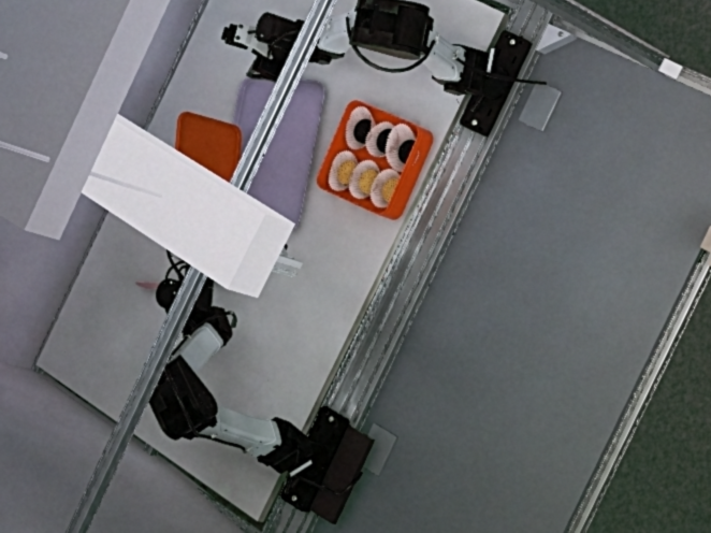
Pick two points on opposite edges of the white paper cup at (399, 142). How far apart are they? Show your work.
True span ≈ 8.3 cm
Edges: (390, 165), (406, 125)
Span in the image = √((406 − 390)² + (165 − 125)²) = 43 px
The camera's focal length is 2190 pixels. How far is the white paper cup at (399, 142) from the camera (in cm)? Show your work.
Depth = focal length × true span ÷ span in the image = 2190 × 8.3 ÷ 43 = 422.7 cm
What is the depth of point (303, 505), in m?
4.19
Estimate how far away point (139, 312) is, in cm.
455.0
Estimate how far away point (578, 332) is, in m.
4.00
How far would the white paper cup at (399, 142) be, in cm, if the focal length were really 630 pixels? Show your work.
Depth = focal length × true span ÷ span in the image = 630 × 8.3 ÷ 43 = 121.6 cm
